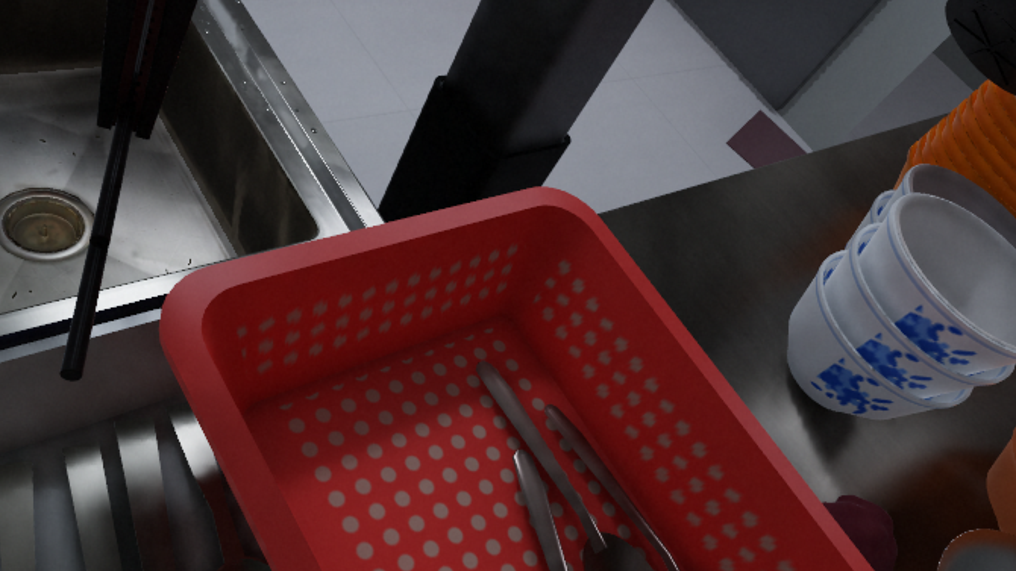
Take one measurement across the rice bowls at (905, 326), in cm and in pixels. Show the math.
Physical size: about 14.3 cm
Opposite edges: (815, 401), (1008, 242)
Size in pixels = sqrt((1008 - 815)^2 + (401 - 242)^2) = 250 px
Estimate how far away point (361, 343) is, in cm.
36.1
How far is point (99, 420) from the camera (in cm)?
31.3
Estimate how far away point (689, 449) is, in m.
0.366
